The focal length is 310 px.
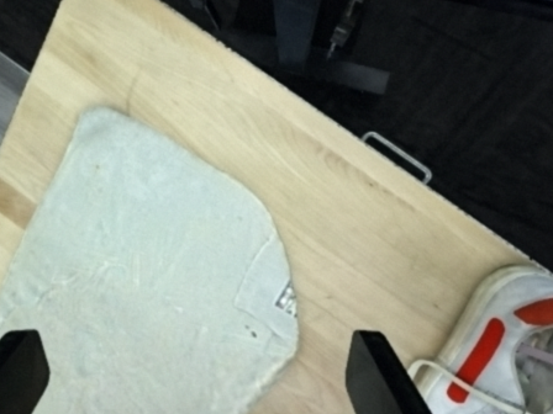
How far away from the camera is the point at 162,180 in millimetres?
330

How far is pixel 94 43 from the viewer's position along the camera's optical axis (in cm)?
30.8

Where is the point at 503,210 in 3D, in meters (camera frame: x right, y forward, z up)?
(0.740, 1.202, -0.012)

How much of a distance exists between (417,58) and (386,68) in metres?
0.095

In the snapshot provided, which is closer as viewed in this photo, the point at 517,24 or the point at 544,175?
the point at 517,24

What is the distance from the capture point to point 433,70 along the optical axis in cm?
111.9

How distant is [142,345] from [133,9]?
1.283 feet

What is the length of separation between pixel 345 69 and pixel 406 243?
830 mm

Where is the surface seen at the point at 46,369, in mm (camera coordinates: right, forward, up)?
(-66, 78, -47)

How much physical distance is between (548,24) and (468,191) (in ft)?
1.750

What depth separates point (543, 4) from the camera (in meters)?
0.323

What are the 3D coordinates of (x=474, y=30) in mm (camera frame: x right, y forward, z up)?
(595, 1096, 553)

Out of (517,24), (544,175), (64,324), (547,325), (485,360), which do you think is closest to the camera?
(547,325)

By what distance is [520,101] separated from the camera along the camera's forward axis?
113.5cm

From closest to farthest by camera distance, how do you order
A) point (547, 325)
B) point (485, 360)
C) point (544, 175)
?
1. point (547, 325)
2. point (485, 360)
3. point (544, 175)

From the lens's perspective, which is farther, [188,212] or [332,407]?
[332,407]

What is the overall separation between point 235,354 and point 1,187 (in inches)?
14.23

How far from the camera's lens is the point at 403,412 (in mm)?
66

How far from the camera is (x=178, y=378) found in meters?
0.381

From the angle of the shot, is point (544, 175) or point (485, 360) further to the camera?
point (544, 175)

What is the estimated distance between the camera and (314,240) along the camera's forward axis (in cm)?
34.5

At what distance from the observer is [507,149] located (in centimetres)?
116.4

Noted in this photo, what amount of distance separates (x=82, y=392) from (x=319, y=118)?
0.472 meters
